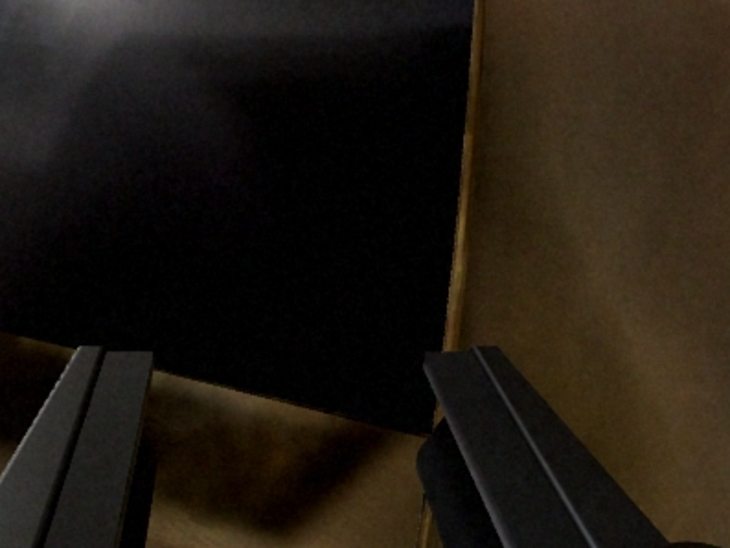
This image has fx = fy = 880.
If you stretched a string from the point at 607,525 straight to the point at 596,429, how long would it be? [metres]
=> Roughly 0.127 m in a straight line.
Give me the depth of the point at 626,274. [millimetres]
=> About 213 mm from the camera.
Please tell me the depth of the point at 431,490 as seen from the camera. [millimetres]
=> The depth is 140 mm.
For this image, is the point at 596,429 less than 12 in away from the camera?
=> Yes.
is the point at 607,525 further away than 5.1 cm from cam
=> Yes.
